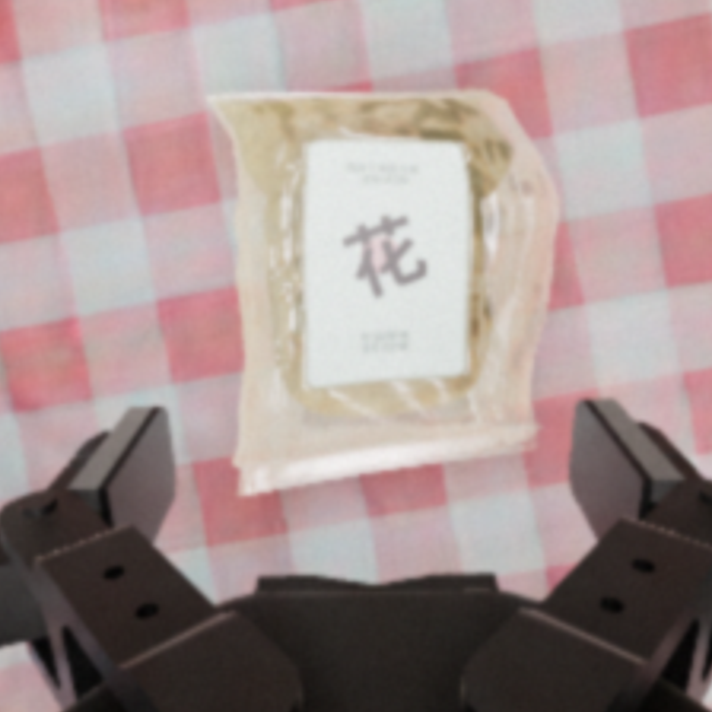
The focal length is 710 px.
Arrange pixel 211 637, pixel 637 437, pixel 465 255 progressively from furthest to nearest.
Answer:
pixel 465 255 > pixel 637 437 > pixel 211 637

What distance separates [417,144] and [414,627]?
0.494 ft

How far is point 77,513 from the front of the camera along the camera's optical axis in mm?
104

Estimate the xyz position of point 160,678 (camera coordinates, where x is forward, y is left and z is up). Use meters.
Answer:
(0.063, 0.018, -0.029)

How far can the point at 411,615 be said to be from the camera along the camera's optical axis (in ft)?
0.272

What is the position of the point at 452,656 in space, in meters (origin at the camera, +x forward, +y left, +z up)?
(0.076, -0.011, -0.033)

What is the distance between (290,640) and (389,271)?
0.136m

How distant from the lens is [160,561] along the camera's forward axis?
0.084 metres

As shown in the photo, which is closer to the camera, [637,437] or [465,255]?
[637,437]

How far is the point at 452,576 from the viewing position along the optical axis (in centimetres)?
9.1

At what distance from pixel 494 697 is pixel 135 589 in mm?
42

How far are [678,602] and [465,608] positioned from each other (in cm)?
2.3

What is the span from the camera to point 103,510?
0.374ft

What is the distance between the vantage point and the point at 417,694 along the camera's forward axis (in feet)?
0.234

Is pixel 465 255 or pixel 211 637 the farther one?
pixel 465 255

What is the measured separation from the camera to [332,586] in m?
0.090

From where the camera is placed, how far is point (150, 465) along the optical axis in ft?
0.447
